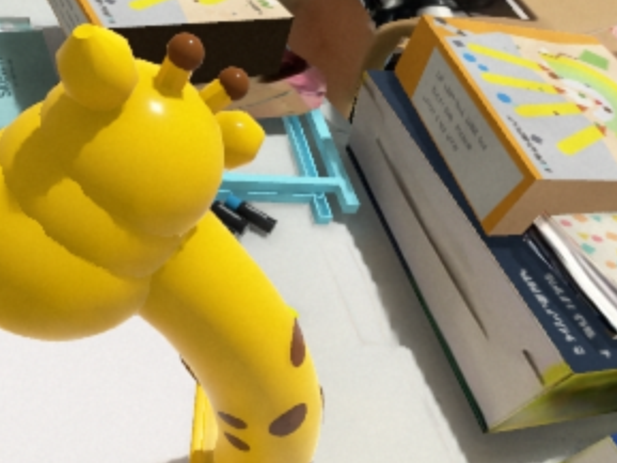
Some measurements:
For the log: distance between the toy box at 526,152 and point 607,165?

Approximately 2.7in.

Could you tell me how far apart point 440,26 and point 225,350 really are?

Approximately 16.5in.

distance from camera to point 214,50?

Approximately 18.7in.

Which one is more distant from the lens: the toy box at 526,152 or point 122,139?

The toy box at 526,152.

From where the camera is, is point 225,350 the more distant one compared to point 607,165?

No.

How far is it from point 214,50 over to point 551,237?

Approximately 12.2in.

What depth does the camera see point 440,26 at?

Approximately 19.1in.

